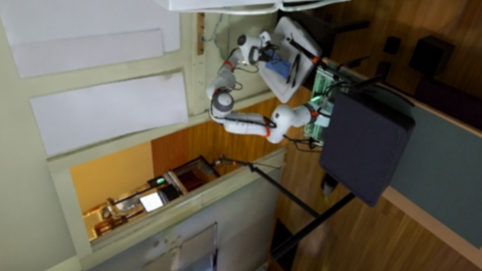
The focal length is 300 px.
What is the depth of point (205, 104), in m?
2.341
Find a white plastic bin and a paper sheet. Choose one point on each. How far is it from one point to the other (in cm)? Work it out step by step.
White plastic bin: pixel (305, 65), depth ≈ 211.2 cm
Paper sheet: pixel (89, 54), depth ≈ 160.3 cm
Gap across the image ≈ 120.4 cm
Depth gap = 211.2 − 160.3 = 50.9 cm
Total distance = √(gap across the image² + depth gap²) = √(120.4² + 50.9²) = 130.7 cm
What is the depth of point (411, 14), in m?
2.067
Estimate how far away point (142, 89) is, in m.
1.883
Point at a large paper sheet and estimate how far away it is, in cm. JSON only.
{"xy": [107, 117], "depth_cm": 183.5}
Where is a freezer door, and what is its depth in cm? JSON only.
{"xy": [173, 2], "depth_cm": 99.0}
